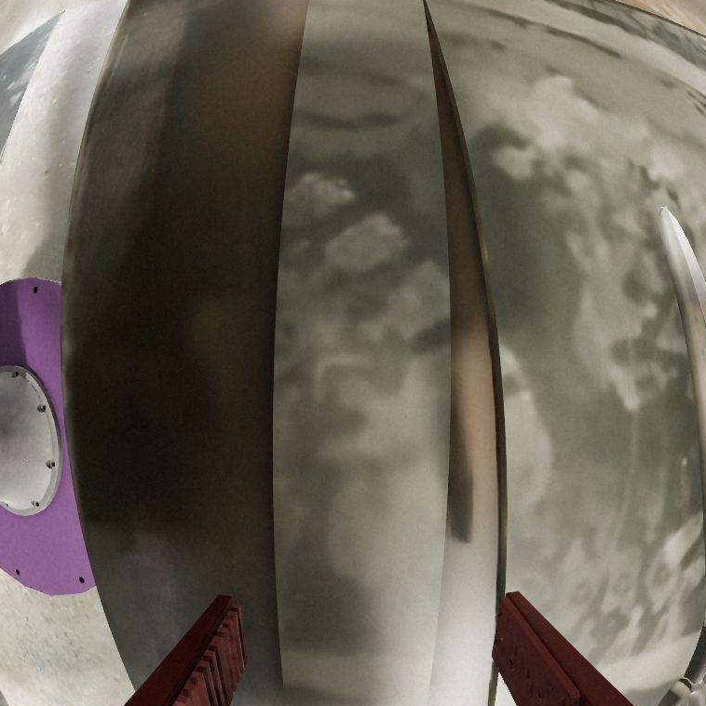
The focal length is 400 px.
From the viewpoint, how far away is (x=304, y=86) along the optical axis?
0.410ft

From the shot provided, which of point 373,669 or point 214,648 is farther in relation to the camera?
point 373,669

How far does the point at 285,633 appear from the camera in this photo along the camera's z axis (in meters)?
0.107

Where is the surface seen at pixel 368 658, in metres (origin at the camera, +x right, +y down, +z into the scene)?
(0.005, 0.103, 0.106)

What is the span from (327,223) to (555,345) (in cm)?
8.2

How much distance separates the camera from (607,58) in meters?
0.127

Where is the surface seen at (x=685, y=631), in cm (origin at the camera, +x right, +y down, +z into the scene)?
(15.1, 12.6, 10.2)

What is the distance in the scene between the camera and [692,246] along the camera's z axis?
0.118 metres

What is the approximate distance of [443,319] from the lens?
11.6cm

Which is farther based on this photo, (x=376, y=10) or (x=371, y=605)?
(x=376, y=10)

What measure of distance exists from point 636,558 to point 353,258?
0.149 meters

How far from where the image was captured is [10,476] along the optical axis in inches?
15.74

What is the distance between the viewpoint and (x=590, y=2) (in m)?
0.132

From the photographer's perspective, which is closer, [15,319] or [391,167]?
[391,167]

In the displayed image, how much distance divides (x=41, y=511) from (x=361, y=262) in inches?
26.96

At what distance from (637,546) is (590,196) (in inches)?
5.14

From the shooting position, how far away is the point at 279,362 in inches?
4.55
